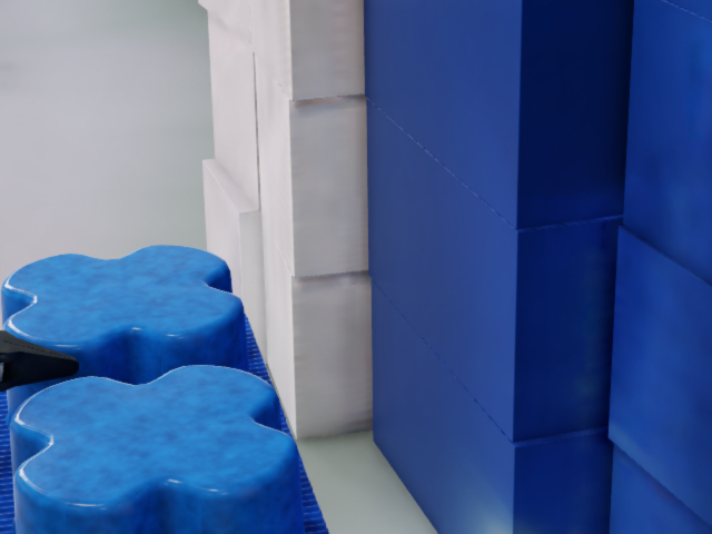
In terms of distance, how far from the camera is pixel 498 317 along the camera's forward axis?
1.128 m

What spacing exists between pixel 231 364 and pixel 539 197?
305 millimetres

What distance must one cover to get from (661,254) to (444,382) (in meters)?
0.267

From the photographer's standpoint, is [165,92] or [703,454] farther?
[165,92]

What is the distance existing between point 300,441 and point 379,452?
70mm

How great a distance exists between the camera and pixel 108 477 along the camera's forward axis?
696 mm

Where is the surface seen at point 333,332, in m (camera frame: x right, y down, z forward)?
(-0.019, 0.054, 1.422)

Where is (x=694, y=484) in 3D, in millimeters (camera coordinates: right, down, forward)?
(206, 132, 1040)

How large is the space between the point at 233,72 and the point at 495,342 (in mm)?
503

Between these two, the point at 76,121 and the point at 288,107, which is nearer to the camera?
the point at 288,107

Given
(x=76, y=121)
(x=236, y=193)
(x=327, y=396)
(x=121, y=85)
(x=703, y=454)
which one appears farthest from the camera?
(x=121, y=85)

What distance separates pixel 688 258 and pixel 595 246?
0.098m

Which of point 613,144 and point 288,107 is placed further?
point 288,107

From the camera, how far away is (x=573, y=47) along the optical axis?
104.4 centimetres

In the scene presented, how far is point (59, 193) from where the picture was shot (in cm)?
201.0

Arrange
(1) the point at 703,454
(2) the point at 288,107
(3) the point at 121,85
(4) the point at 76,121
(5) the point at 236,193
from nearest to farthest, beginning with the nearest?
(1) the point at 703,454 < (2) the point at 288,107 < (5) the point at 236,193 < (4) the point at 76,121 < (3) the point at 121,85

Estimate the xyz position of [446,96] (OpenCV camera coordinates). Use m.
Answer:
(0.062, -0.116, 1.165)

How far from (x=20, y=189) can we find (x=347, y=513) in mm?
831

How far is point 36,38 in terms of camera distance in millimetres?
2626

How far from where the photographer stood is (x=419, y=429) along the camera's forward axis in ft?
4.340

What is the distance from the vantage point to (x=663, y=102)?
100.8 cm

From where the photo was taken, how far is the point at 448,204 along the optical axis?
119.0 centimetres

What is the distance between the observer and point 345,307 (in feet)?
4.646
